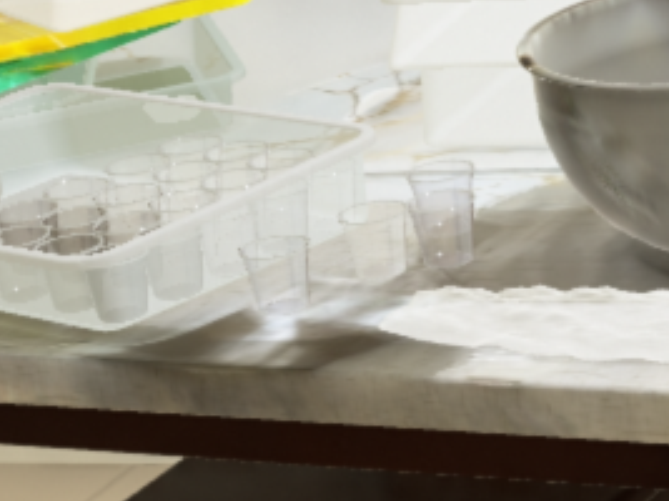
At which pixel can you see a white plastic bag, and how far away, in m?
(575, 319), 2.164 m

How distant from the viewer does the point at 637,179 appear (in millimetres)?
2214

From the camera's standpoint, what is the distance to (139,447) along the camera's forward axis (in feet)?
7.843

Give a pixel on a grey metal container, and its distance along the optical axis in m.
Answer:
(665,103), 2.181 m

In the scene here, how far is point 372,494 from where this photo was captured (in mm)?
2984

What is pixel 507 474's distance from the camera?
225.4 cm

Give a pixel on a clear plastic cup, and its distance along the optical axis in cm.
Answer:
(359, 224), 231.8 cm

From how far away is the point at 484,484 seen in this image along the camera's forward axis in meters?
2.968

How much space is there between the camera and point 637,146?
220.0cm

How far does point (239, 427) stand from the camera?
2344 millimetres

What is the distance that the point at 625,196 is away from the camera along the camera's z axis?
223.2 centimetres
